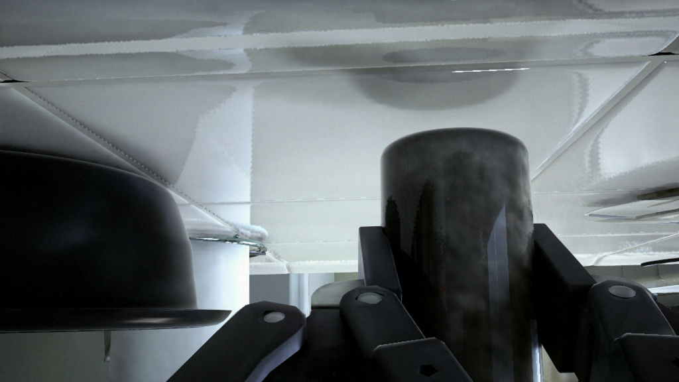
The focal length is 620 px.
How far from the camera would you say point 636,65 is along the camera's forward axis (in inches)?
5.80

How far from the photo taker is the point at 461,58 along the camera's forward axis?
141mm

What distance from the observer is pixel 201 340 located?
38.7 centimetres

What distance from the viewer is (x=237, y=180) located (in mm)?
254

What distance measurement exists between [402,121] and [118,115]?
8.1 centimetres

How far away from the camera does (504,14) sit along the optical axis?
109 millimetres

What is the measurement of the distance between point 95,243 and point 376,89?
0.107 meters

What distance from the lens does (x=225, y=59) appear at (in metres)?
0.138

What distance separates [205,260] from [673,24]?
0.326m

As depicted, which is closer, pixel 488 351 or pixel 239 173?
pixel 488 351

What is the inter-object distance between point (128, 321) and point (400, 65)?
115 millimetres

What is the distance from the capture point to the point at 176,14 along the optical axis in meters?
0.106

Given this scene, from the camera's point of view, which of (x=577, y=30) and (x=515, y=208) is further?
(x=515, y=208)

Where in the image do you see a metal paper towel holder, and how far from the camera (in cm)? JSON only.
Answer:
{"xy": [195, 238], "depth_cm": 37.8}

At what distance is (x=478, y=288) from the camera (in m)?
0.138

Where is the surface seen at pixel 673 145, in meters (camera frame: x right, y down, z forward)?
(0.116, -0.016, 0.216)

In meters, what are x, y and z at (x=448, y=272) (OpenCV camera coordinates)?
(0.024, 0.018, 0.139)

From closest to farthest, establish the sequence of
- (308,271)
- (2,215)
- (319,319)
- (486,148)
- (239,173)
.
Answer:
(319,319)
(486,148)
(2,215)
(239,173)
(308,271)
